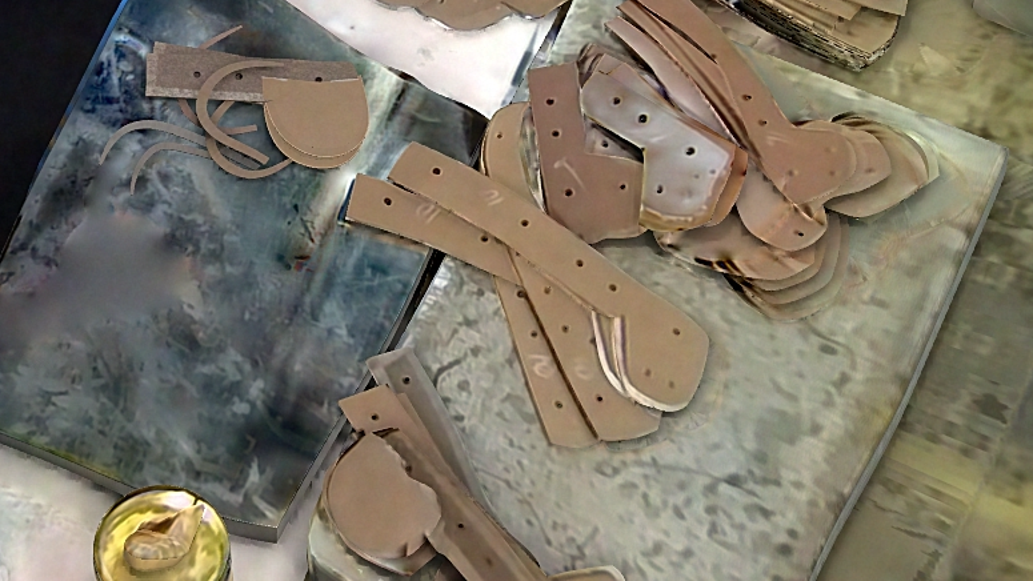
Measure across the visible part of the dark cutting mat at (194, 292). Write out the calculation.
Actual size ≈ 34.8 cm
Endpoints: (98, 484), (326, 29)
Apparent size = √((326 - 98)² + (484 - 29)²) = 509 px
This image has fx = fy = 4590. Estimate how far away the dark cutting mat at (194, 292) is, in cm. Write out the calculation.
Distance from the camera = focal length × actual size / apparent size = 4590 × 34.8 / 509 = 313.8 cm
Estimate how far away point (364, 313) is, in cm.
295.4
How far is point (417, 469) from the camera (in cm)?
287.5
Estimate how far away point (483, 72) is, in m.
3.074
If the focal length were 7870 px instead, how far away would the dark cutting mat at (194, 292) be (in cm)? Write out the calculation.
Distance from the camera = focal length × actual size / apparent size = 7870 × 34.8 / 509 = 538.1 cm
